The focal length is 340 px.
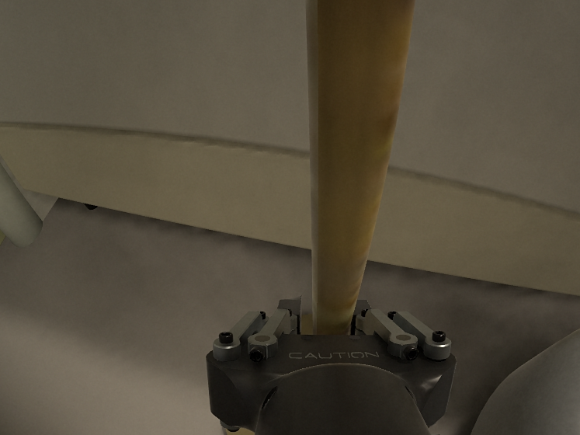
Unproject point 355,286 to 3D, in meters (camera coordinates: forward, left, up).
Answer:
(0.122, -0.024, -0.025)

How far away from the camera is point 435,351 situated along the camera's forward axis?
108 mm

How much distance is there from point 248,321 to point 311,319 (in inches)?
15.54

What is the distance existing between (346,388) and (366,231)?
1.68 inches

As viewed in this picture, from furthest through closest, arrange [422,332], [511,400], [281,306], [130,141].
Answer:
1. [130,141]
2. [511,400]
3. [281,306]
4. [422,332]

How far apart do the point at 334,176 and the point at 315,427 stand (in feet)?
0.179

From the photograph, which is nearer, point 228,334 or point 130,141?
point 228,334

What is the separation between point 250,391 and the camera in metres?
0.099

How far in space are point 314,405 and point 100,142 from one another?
1.451 feet

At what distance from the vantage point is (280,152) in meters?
0.360

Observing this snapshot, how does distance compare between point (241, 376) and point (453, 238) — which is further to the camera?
point (453, 238)

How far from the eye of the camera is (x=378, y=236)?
431 millimetres

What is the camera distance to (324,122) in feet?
0.221

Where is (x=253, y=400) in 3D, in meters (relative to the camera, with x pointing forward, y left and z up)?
(0.096, 0.012, -0.057)

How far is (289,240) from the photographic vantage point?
1.581 feet

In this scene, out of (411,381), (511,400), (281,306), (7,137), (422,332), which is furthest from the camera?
(7,137)

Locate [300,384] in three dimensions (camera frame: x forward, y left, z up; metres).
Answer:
(0.082, -0.003, -0.043)

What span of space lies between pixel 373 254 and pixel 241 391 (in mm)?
387

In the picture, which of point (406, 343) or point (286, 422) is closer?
point (286, 422)

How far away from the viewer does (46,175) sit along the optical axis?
1.623 ft

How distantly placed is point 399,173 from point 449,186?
0.057m

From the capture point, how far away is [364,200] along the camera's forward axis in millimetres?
83

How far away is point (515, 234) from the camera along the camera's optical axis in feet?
1.200
